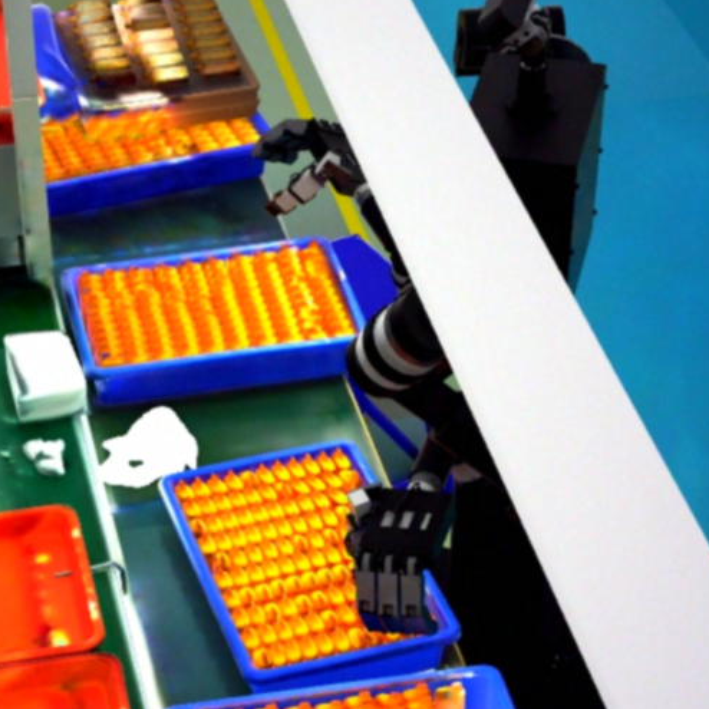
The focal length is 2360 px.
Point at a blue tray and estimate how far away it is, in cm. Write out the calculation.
Pixel: (154, 385)
Endpoints: (74, 337), (355, 300)
Size in the image = sqrt((355 - 74)^2 + (337 - 300)^2) = 283 px
Physical size: about 47.2 cm
Depth = focal length * physical size / size in the image = 2360 * 47.2 / 283 = 393.6 cm
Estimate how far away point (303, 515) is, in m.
3.494
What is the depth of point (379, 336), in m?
3.006
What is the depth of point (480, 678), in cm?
320.7
